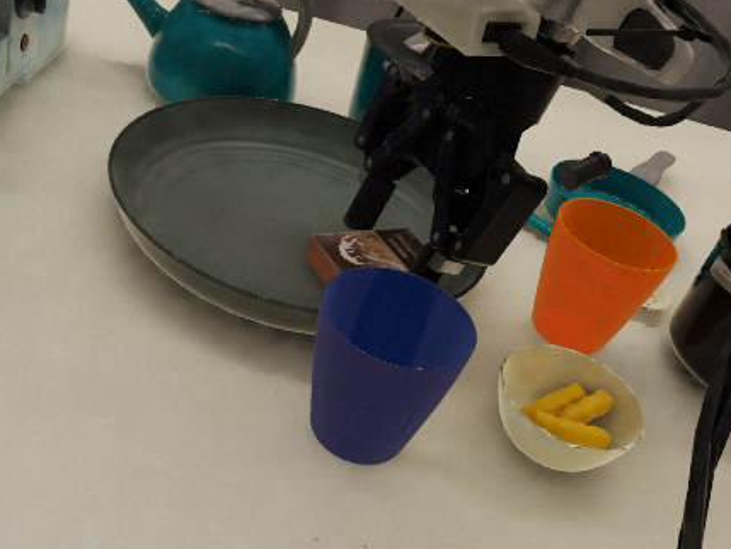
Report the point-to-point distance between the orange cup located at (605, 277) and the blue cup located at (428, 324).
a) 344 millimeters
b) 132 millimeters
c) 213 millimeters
b
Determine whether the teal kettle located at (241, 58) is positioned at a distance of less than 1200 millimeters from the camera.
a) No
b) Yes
b
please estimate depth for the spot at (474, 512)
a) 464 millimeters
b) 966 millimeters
a
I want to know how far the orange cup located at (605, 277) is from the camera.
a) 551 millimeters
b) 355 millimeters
a
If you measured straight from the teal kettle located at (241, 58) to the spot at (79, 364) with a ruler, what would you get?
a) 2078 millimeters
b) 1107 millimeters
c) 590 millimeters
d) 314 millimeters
d
